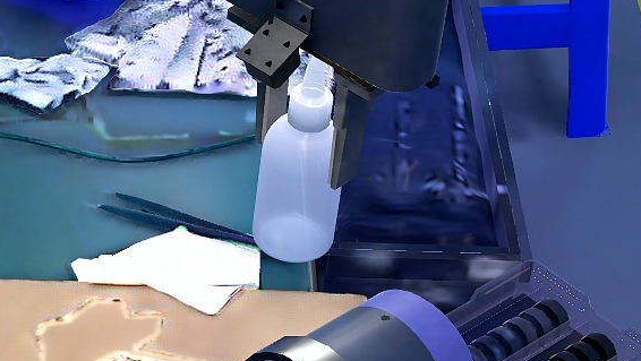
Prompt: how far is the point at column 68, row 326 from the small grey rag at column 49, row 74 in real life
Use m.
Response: 0.27

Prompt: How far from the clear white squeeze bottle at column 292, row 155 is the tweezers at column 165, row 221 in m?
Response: 0.20

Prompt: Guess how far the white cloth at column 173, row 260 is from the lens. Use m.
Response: 1.62

